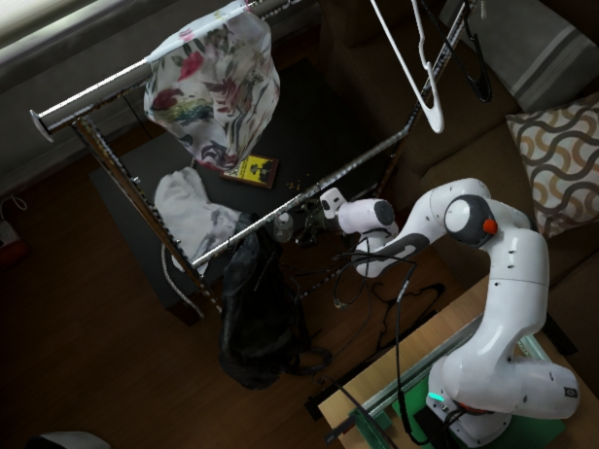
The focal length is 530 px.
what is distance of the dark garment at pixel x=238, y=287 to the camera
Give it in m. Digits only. 1.40
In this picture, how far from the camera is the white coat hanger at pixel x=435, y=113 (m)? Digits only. 0.82
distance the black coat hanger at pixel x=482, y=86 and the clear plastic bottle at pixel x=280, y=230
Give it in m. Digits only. 0.90
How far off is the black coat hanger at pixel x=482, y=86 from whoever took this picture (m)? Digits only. 0.83
